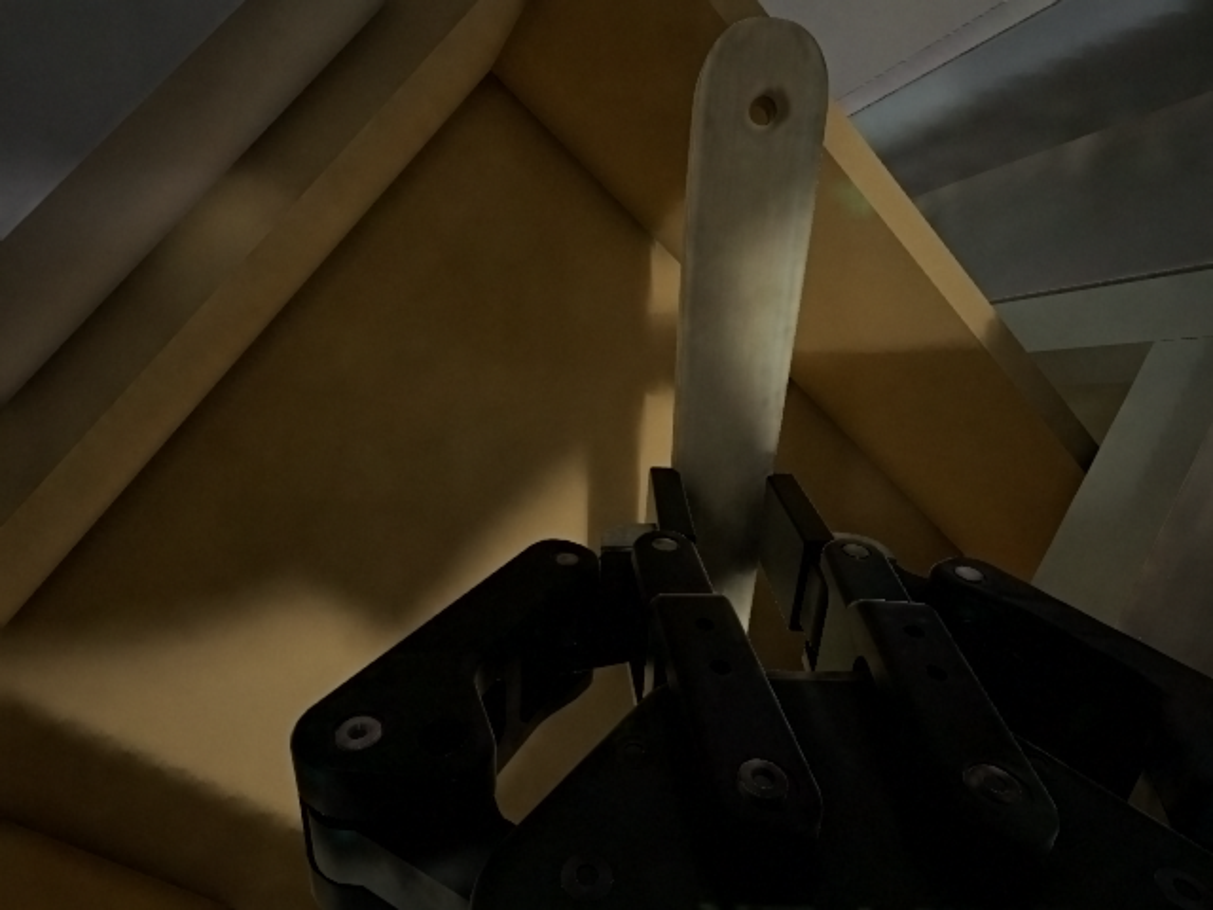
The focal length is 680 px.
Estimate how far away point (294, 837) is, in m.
0.233
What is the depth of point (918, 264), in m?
0.203
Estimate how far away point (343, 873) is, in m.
0.080
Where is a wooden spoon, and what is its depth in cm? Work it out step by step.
Pixel: (745, 217)
Edges: (678, 314), (795, 329)
Size in the image = √((795 - 678)² + (329 - 314)²) = 118 px
Physical size ≈ 2.7 cm
Distance from the camera = focal length × physical size / size in the image = 680 × 2.7 / 118 = 15.6 cm
